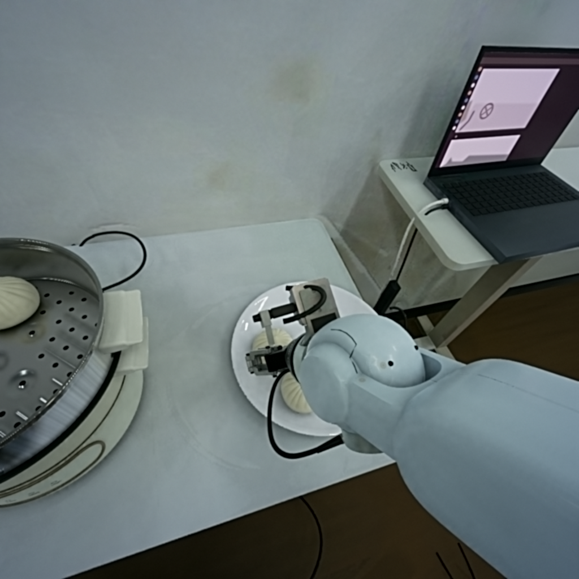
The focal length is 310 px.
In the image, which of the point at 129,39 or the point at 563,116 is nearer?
the point at 129,39

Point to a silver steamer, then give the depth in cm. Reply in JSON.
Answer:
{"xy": [60, 278], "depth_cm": 46.8}

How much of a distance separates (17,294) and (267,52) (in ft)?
1.77

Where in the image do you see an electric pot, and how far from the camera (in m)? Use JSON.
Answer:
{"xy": [42, 485], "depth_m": 0.383}

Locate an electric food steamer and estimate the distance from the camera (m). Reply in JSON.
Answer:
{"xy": [30, 469], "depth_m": 0.343}

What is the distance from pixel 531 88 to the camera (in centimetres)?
60.5

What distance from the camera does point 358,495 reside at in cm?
110.7

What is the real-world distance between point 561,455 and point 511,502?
29mm

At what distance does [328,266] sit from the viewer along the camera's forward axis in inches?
29.15

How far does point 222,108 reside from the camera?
578 millimetres

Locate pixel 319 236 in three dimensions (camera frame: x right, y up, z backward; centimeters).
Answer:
(7.8, 13.8, -80.1)

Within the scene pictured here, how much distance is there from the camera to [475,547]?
14.9cm

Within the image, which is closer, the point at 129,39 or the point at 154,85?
the point at 129,39

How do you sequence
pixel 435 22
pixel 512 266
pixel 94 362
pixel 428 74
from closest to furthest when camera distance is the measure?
pixel 94 362 < pixel 435 22 < pixel 428 74 < pixel 512 266

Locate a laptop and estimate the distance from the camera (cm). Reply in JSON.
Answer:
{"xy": [475, 150], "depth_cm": 67.4}

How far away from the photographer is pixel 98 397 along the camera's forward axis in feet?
1.21

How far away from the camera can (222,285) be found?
2.209 feet

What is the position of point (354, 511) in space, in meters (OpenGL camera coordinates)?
(0.229, -0.781, -1.075)

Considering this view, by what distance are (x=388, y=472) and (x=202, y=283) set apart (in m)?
1.03

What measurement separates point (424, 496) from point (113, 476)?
456mm

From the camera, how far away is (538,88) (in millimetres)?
610
